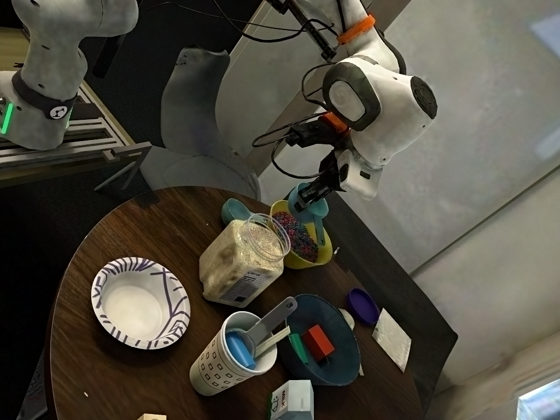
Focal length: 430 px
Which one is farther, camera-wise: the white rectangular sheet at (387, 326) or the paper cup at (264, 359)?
the white rectangular sheet

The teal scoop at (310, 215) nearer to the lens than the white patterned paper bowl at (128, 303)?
no

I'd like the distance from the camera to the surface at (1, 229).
175.8cm

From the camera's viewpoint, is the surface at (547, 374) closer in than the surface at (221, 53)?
yes

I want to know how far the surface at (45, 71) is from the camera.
86.1cm

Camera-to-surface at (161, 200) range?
83.3cm

